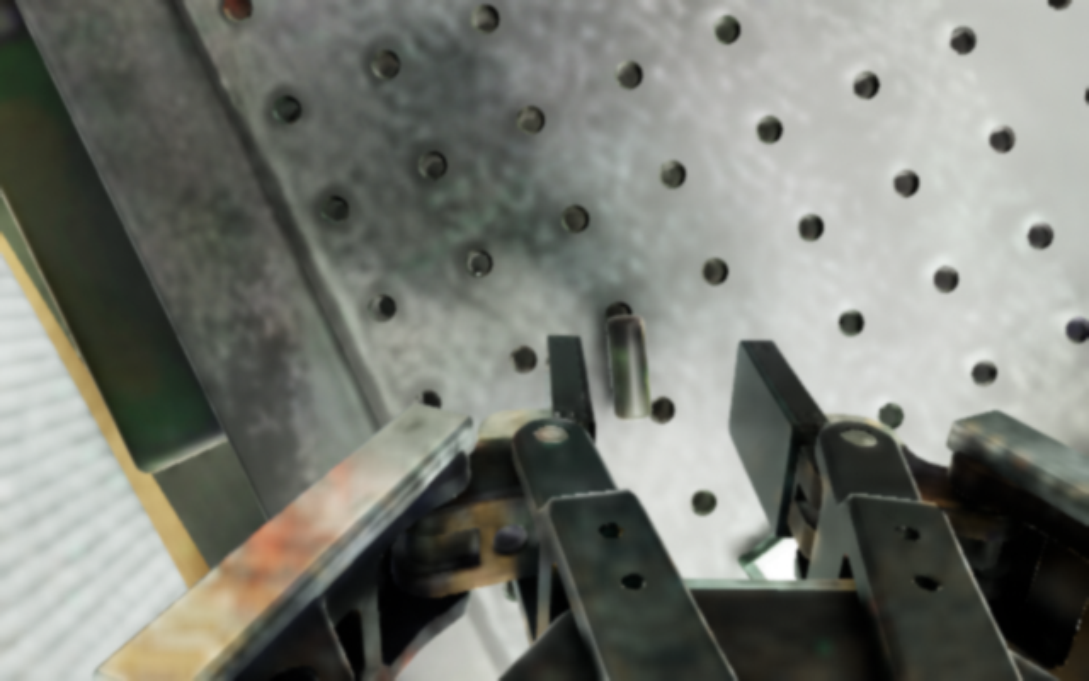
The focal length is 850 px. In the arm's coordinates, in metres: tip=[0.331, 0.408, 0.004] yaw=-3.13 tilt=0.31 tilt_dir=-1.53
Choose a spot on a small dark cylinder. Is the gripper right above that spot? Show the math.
Small dark cylinder: at (625, 392)
Spot straight below the gripper: (641, 366)
Gap right in the image: about -0.004 m
Gap up in the image: about -0.006 m
Image right, in the arm's axes = (cos(yaw), sin(yaw)) = (cos(-3.13), sin(-3.13)) = (-1.000, -0.012)
Image up, in the arm's axes = (-sin(yaw), cos(yaw)) = (0.012, -1.000)
Move = gap right * image right + gap up * image up = -0.004 * (-1.000, -0.012) + (-0.006) * (0.012, -1.000) = (0.004, 0.006) m
Target = tip + move = (0.331, 0.408) + (0.004, 0.006) = (0.335, 0.414) m
Distance to move = sqrt(0.004^2 + 0.006^2) = 0.007 m
Lined up (within 0.02 m)? 0.007 < 0.02, so yes
